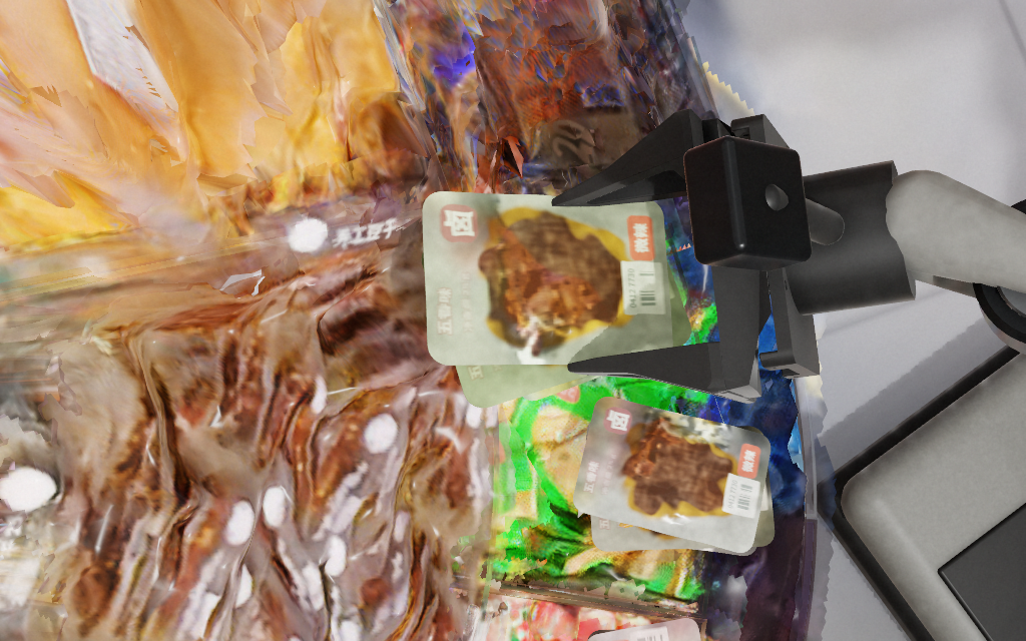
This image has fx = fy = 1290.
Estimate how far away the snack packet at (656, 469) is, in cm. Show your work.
Real size: about 11.2 cm
Edges: (583, 452), (762, 495)
Apparent size = sqrt((762 - 583)^2 + (495 - 452)^2) = 184 px
Depth = focal length * real size / apparent size = 1290 * 11.2 / 184 = 78.5 cm
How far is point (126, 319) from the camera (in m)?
0.55
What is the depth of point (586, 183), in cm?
56.0
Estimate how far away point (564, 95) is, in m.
0.79
